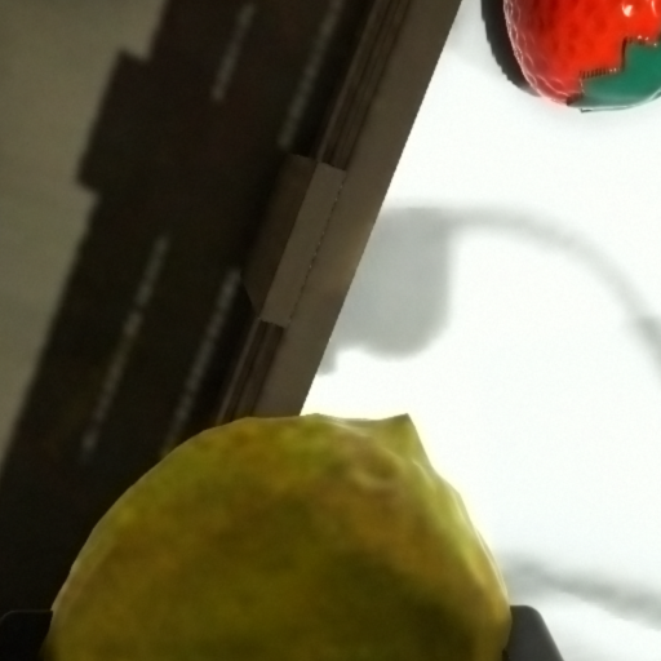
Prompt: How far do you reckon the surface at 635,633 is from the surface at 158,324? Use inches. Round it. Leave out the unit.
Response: 6

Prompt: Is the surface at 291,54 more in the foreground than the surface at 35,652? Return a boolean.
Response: false

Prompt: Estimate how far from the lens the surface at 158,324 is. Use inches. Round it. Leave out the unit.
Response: 8

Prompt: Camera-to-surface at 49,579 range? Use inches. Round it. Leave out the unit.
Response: 9

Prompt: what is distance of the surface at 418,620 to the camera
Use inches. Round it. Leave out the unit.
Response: 3

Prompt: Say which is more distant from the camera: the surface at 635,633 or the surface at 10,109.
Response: surface at 635,633

